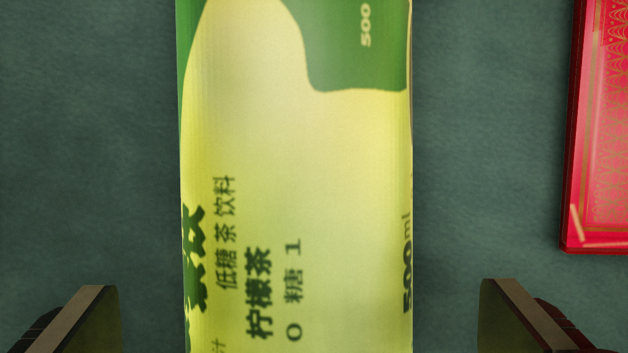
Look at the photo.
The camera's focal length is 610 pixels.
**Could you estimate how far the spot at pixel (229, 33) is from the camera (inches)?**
5.1 inches.

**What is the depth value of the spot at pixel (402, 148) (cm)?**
14.3 centimeters.

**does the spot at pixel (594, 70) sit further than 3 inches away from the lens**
Yes.

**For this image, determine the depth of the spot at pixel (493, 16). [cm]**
18.8 centimeters.

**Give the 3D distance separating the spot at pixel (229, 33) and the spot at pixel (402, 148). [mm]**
47 millimeters.

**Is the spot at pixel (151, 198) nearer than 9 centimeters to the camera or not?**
No.

